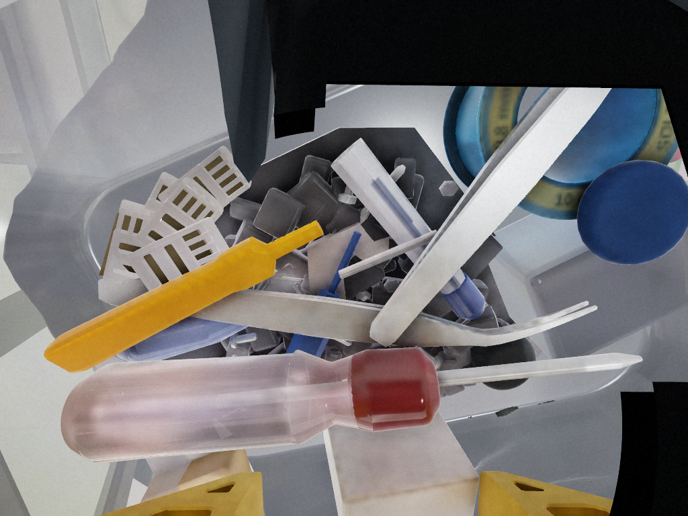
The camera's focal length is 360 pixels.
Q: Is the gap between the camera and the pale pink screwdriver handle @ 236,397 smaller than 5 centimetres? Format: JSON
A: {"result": false}
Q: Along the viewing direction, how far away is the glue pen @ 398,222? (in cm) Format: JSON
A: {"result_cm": 8.1}
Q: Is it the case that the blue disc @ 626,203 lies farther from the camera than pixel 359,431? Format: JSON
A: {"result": false}
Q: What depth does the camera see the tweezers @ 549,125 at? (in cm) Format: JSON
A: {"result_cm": 6.2}
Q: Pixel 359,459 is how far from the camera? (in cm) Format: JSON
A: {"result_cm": 9.3}
